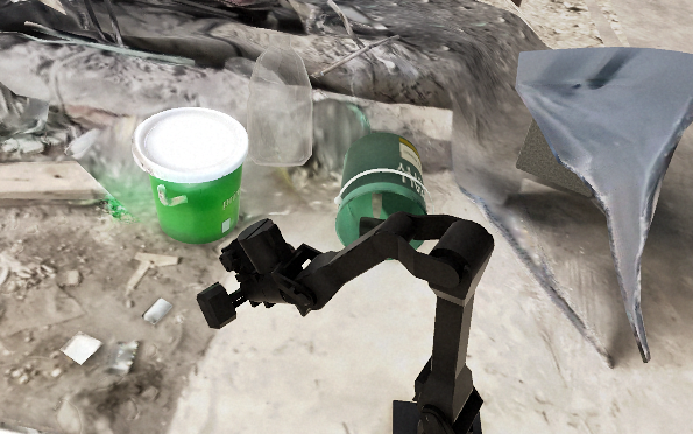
Q1. Is it the white rectangular slab at (77, 349) or the pale wooden plank at (32, 179) that's farther from the camera?
A1. The pale wooden plank.

Q2. How far does the blue-grey panel at (588, 112) sit from the pale wooden plank at (32, 179), in inches?
A2. 43.1 inches.

Q3. Which one is more distant from the lens: the point at (663, 147) or the point at (397, 208)?
A3. The point at (397, 208).

Q4. The dark green pail at (366, 165) is how far from the camera, in inches?
A4. 47.6 inches.

Q5. Okay, the point at (315, 251) versus the point at (165, 202): which one's closer to the camera?
A5. The point at (315, 251).

